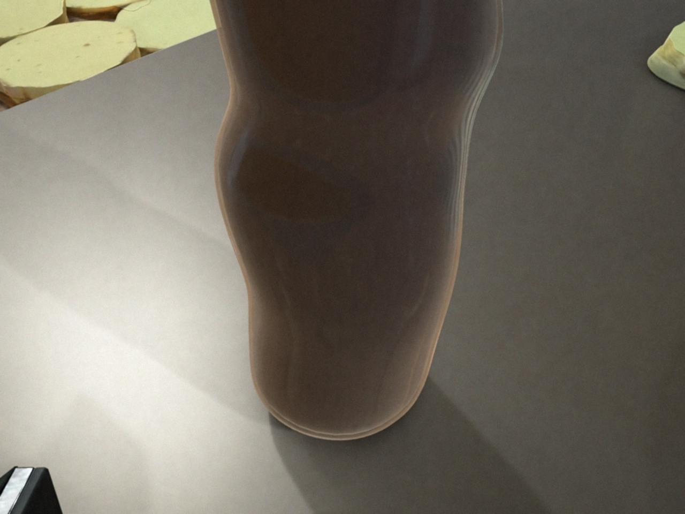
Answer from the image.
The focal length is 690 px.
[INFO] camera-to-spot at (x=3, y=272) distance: 36.2 centimeters
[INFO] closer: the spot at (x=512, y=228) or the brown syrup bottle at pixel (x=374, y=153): the brown syrup bottle at pixel (x=374, y=153)
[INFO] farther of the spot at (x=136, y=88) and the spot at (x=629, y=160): the spot at (x=136, y=88)
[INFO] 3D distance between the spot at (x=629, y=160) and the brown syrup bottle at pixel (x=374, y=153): 31.7 centimeters
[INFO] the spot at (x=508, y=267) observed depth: 36.2 centimeters
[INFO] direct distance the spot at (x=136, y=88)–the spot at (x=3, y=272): 19.9 centimeters
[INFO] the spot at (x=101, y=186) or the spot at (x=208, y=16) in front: the spot at (x=101, y=186)
